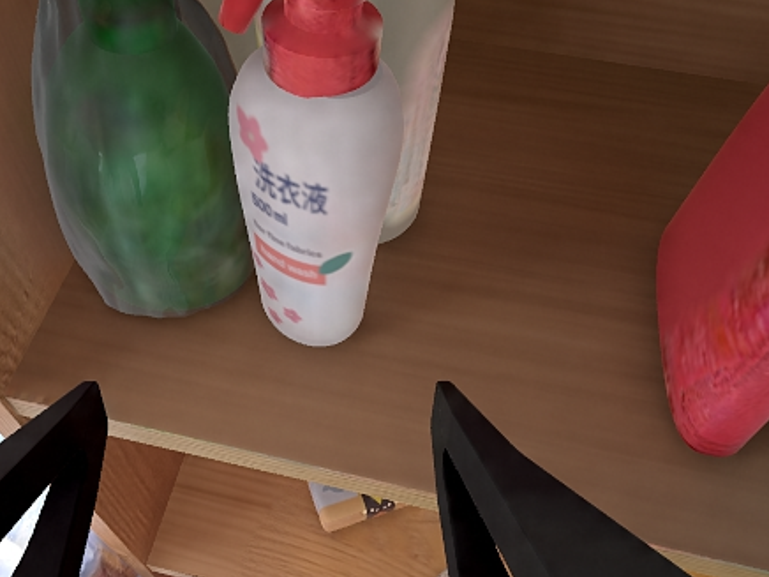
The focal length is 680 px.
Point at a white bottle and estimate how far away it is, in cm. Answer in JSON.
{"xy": [327, 156], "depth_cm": 19.5}
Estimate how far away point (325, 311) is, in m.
0.27
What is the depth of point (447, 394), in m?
0.14
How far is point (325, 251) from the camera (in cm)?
23.1
